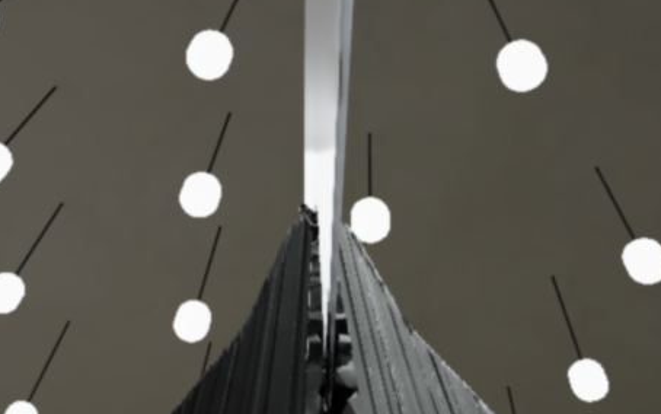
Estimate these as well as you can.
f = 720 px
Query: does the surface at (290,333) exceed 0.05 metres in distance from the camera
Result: yes
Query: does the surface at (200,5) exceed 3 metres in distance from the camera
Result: no
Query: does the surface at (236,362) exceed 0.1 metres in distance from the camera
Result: no
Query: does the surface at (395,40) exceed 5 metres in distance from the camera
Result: no
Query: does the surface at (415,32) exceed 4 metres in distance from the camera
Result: no
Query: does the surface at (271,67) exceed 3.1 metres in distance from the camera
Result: no
